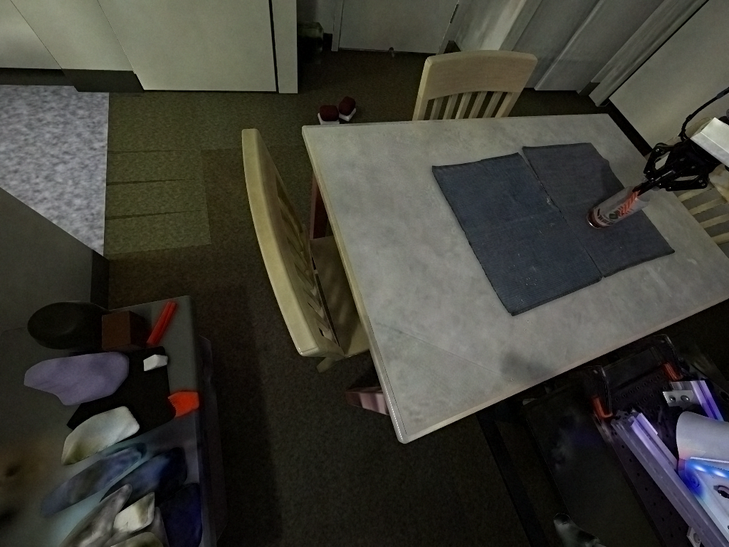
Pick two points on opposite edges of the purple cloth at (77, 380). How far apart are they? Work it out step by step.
Physical size ≈ 10.2 cm
Endpoints: (74, 356), (80, 403)
Size in pixels = √((80 − 74)² + (403 − 356)²) = 47 px
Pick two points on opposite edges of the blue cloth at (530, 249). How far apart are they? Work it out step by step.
Physical size ≈ 43.2 cm
Endpoints: (482, 159), (557, 298)
Size in pixels = √((557 − 482)² + (298 − 159)²) = 158 px
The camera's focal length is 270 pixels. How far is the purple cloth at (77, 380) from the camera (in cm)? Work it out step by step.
Distance = focal length × physical size / size in pixels = 270 × 10.2 / 47 = 58.6 cm
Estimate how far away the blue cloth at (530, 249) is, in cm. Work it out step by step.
Distance = focal length × physical size / size in pixels = 270 × 43.2 / 158 = 73.8 cm
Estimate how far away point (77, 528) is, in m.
0.509
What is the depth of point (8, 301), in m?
0.720
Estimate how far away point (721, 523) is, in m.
0.474
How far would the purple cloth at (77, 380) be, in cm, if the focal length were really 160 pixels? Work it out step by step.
Distance = focal length × physical size / size in pixels = 160 × 10.2 / 47 = 34.7 cm
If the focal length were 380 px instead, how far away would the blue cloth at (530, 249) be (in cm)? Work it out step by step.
Distance = focal length × physical size / size in pixels = 380 × 43.2 / 158 = 103.9 cm
